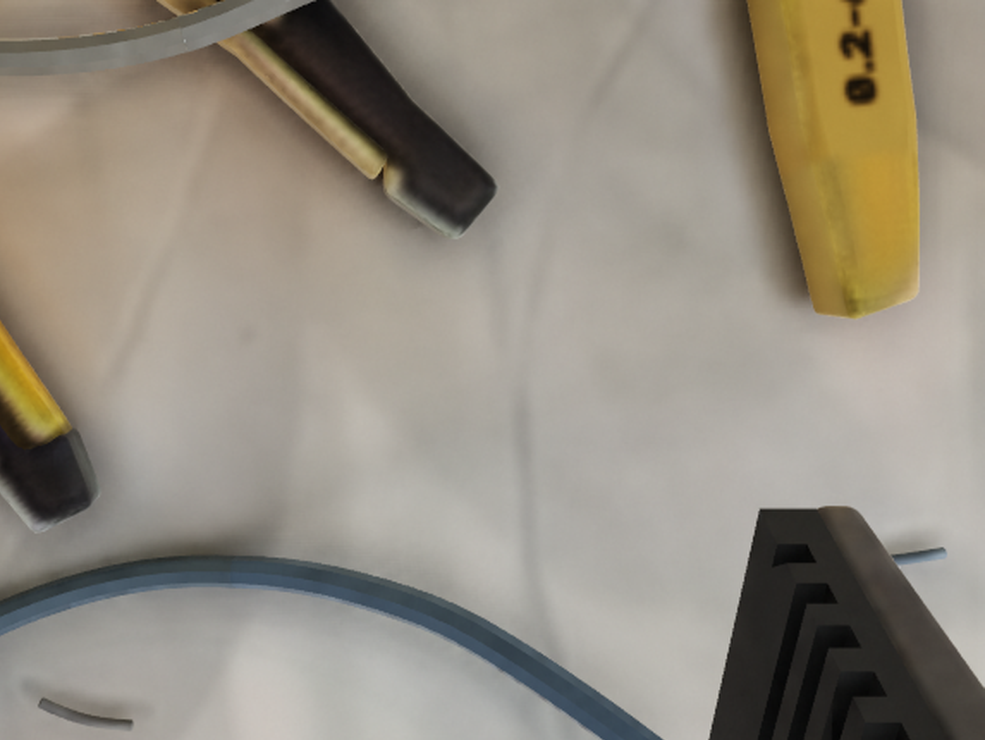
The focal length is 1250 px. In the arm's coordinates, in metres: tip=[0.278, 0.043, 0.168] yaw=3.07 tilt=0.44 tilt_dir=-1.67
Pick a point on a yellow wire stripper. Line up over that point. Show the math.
Yellow wire stripper: at (827, 172)
Going straight down, the gripper lands at: (258, 445)
Error right in the picture ≈ 0.076 m
Error up in the picture ≈ 0.040 m
Picture right, in the arm's axes = (cos(yaw), sin(yaw)) = (cos(3.07), sin(3.07)) = (-0.997, 0.072)
Picture up, in the arm's axes = (-sin(yaw), cos(yaw)) = (-0.072, -0.997)
Move = error right · picture right + error up · picture up = 0.076 · (-0.997, 0.072) + 0.040 · (-0.072, -0.997) = (-0.079, -0.034) m
New position = tip + move = (0.278, 0.043) + (-0.079, -0.034) = (0.199, 0.009) m
Length of the move = √((-0.079)² + (-0.034)²) = 0.086 m
Lined up before the move (within 0.02 m)? 0.086 ≥ 0.02, so no
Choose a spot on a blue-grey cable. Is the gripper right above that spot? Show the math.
Blue-grey cable: at (363, 587)
Going straight down, the gripper lands at: (258, 445)
Error right in the picture ≈ 0.015 m
Error up in the picture ≈ -0.017 m
Picture right, in the arm's axes = (cos(yaw), sin(yaw)) = (cos(3.07), sin(3.07)) = (-0.997, 0.072)
Picture up, in the arm's axes = (-sin(yaw), cos(yaw)) = (-0.072, -0.997)
Move = error right · picture right + error up · picture up = 0.015 · (-0.997, 0.072) + (-0.017) · (-0.072, -0.997) = (-0.014, 0.018) m
New position = tip + move = (0.278, 0.043) + (-0.014, 0.018) = (0.264, 0.061) m
Length of the move = √((-0.014)² + 0.018²) = 0.023 m
Lined up (within 0.02 m)? 0.023 ≥ 0.02, so no
